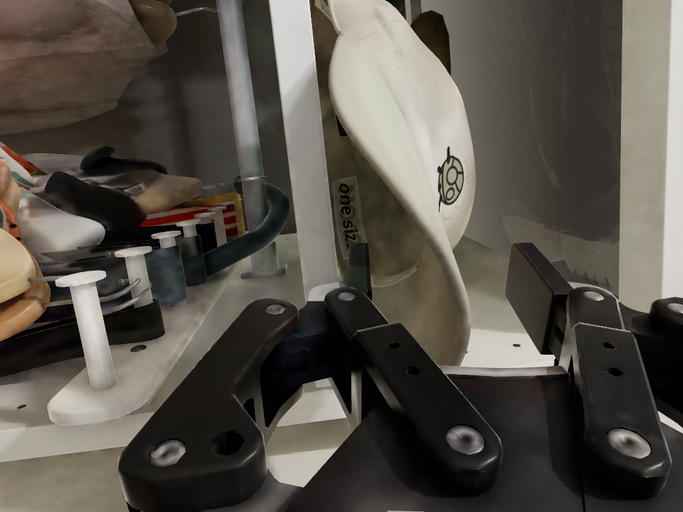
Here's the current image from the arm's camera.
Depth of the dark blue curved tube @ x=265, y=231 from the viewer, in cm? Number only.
47.0
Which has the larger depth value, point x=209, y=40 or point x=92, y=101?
point x=209, y=40
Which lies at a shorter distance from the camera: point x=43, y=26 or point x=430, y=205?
point x=430, y=205
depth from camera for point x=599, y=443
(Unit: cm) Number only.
7.4
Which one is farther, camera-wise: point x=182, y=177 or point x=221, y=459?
point x=182, y=177
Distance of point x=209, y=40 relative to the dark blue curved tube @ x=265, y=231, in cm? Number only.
46.0
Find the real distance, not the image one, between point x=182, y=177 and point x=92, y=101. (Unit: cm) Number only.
22.3
